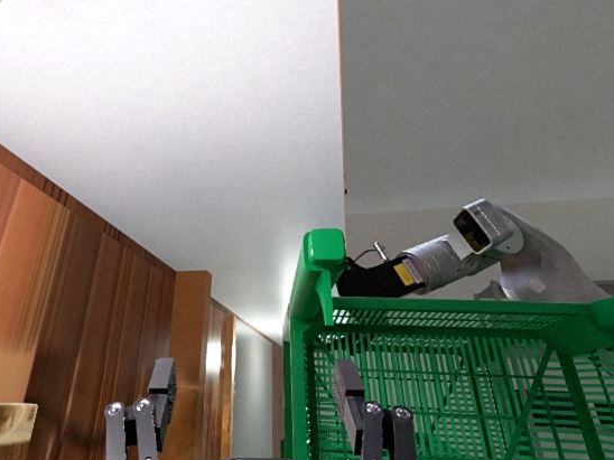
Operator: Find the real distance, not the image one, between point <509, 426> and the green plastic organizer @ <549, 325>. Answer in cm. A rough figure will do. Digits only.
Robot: 19
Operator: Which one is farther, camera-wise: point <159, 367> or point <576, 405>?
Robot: point <576, 405>
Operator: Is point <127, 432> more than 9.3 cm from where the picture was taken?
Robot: Yes.
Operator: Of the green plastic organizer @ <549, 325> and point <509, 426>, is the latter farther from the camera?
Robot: Yes.
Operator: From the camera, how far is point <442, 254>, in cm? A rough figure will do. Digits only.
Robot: 52
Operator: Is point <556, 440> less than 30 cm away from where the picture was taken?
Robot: No.
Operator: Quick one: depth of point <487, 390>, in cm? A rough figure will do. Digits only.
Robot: 43
